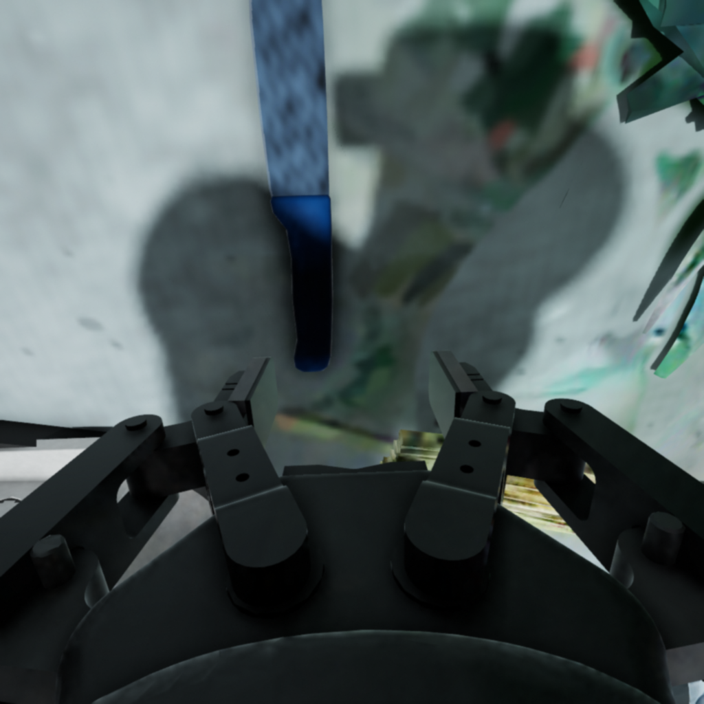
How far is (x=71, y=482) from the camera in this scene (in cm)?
8.6

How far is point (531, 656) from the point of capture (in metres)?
0.030

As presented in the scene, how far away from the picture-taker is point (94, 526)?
84 mm

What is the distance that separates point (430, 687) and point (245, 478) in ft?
0.194

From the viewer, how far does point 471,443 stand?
3.41 inches

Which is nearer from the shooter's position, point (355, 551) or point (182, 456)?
point (355, 551)

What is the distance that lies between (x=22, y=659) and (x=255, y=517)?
38mm

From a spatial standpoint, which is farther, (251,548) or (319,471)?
(319,471)

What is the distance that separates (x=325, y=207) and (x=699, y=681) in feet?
2.134

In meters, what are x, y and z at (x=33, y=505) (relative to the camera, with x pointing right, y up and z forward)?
(-0.061, -0.030, 0.080)

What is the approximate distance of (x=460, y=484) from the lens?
0.241 ft

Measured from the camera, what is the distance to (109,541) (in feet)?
0.291

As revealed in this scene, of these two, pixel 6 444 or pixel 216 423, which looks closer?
pixel 216 423

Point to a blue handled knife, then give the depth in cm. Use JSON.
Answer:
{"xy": [292, 86], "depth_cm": 17.0}

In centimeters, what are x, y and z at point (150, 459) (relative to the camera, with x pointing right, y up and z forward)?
(-5.1, -2.7, 10.5)

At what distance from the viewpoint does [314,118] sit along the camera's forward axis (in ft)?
0.578

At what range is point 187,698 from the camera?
0.027m

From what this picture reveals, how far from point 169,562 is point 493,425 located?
6.7 cm
